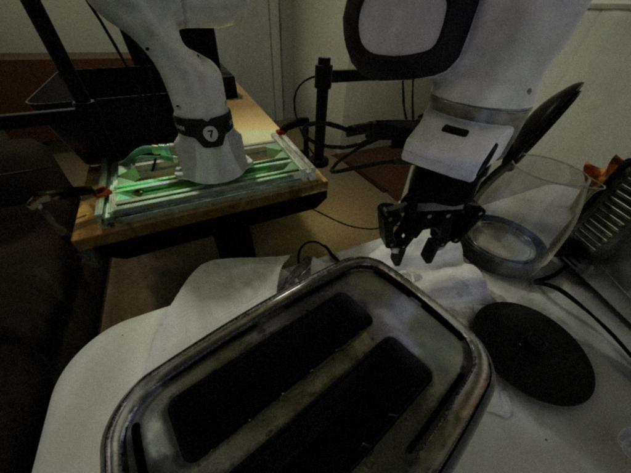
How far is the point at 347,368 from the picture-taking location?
0.520 ft

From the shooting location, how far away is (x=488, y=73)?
200mm

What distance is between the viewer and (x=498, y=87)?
20.2 cm

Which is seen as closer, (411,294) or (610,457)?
(411,294)

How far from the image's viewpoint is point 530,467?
0.878ft

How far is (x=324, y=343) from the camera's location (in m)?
0.25

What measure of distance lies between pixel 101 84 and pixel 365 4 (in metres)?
1.07

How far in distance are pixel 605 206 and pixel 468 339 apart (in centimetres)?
44.7

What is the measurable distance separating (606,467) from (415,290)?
0.31 metres

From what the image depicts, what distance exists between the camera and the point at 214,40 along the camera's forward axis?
109.2 centimetres

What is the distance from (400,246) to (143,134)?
76.6 cm

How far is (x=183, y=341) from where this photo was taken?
0.34 meters

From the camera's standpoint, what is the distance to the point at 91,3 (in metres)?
0.38

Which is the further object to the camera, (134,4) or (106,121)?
(106,121)

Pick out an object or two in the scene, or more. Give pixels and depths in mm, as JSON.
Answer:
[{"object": "metal utensil", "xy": [306, 265], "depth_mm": 441}, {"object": "black power cord", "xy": [535, 282], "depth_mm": 434}]

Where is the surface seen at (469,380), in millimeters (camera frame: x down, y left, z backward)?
(87, -93, -154)

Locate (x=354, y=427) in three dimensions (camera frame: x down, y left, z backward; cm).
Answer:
(17.4, -3.5, -23.2)

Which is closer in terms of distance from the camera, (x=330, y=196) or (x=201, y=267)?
(x=201, y=267)
